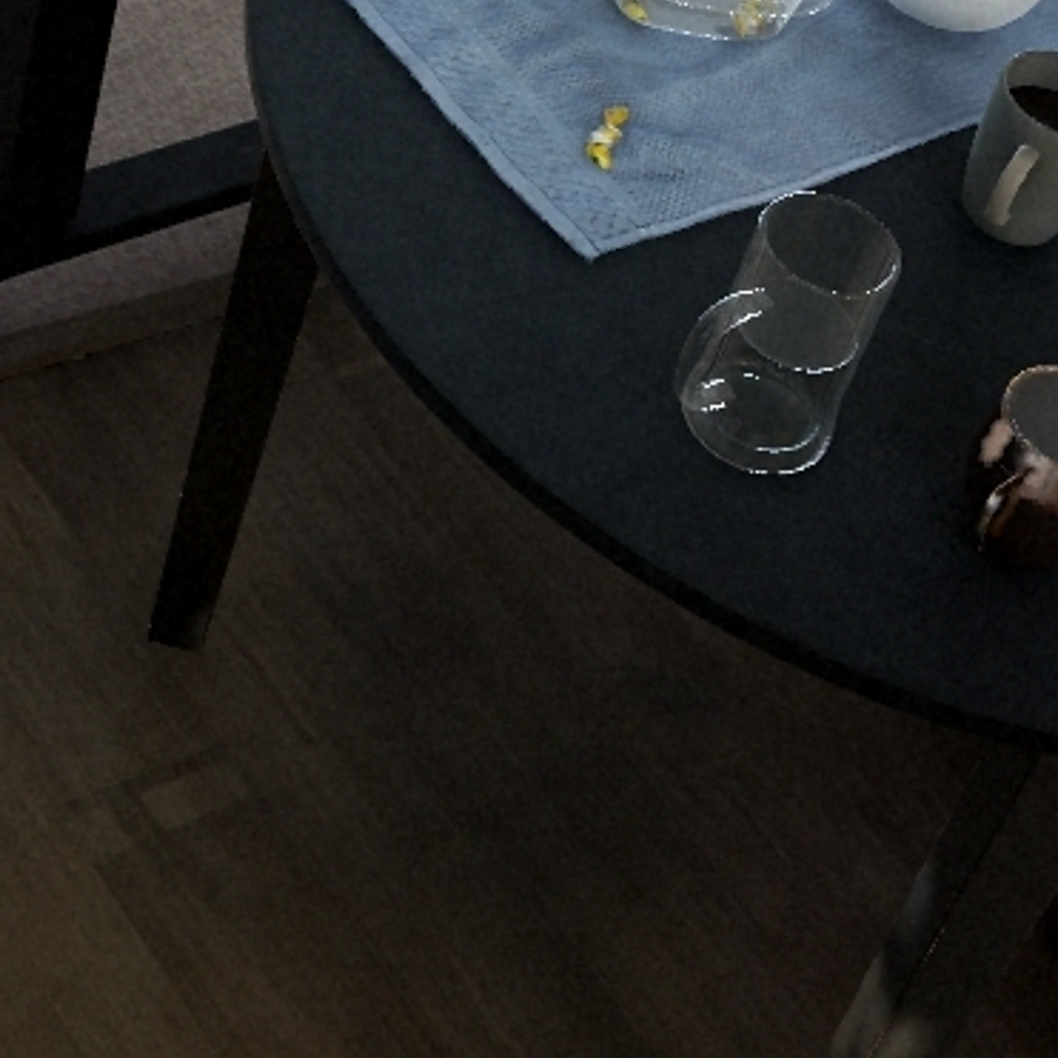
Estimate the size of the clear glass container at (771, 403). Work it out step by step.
Real span ≈ 17.2 cm
Edge pixels: (727, 464), (838, 197)
Span in pixels = √((838 - 727)² + (464 - 197)²) = 289 px
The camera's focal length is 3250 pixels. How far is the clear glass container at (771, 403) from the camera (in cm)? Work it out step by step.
Depth = focal length × real span / span in pixels = 3250 × 17.2 / 289 = 193.4 cm
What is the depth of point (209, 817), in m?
2.564
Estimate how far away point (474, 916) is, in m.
2.569
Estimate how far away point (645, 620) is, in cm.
284.0
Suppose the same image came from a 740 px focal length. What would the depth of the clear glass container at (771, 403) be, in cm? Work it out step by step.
Depth = focal length × real span / span in pixels = 740 × 17.2 / 289 = 44.0 cm
